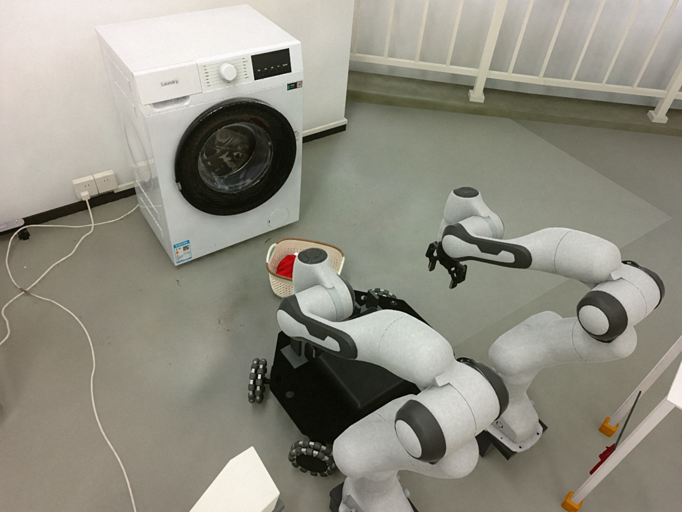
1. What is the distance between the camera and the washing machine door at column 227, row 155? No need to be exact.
196cm
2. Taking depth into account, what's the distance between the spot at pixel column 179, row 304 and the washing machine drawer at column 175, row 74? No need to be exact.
86cm
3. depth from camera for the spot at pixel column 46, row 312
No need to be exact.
197cm
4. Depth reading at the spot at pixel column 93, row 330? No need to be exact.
193cm
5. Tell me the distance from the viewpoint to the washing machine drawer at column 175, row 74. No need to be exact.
167cm
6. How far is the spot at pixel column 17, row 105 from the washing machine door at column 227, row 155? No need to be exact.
83cm
